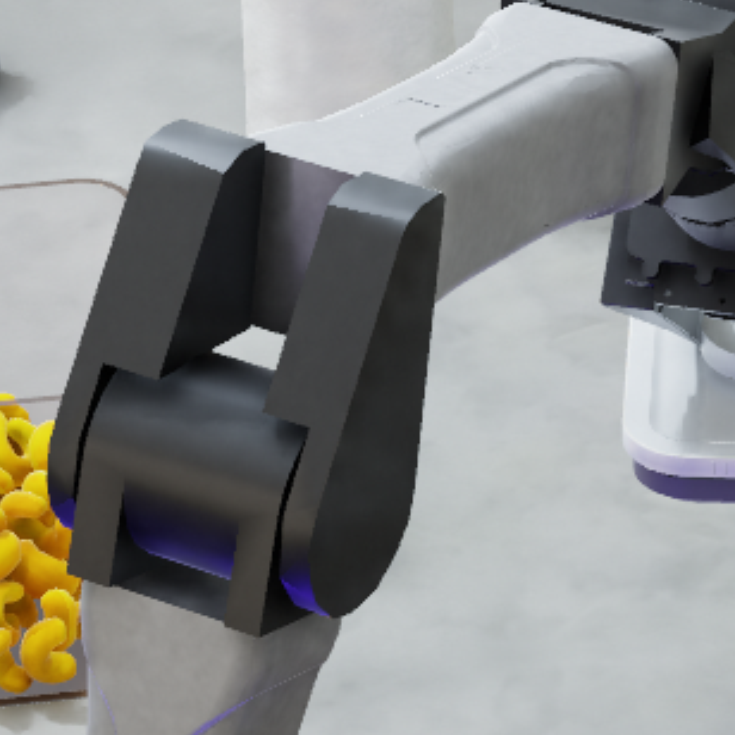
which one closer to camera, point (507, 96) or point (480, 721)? point (507, 96)
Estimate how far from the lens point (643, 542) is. 2.01 m
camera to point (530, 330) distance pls 2.14 m
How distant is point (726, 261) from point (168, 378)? 0.38 m
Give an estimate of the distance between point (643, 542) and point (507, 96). 0.57 m
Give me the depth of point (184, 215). 1.38 m
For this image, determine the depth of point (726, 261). 1.71 m
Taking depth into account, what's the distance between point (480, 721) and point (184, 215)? 0.57 m
